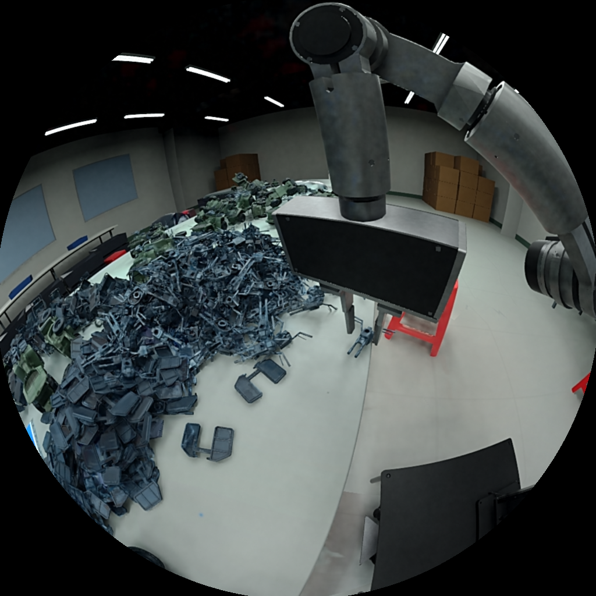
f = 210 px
- Depth difference? the green toy truck at [256, 206] vs. the loose panel at [225, 451]. Give it in centimeters. Round it. Leave out the unit.
= 75
- How far back from the lens is the spot at pixel [280, 194] in centimeters? Round it. Leave out the unit.
= 98
- What's the range from the camera to the spot at pixel [108, 306] in centimeters? Round it. Leave out the unit.
= 34
- please estimate depth for the spot at pixel [432, 424]
Give it in centimeters. Round it. Leave out the unit.
= 71
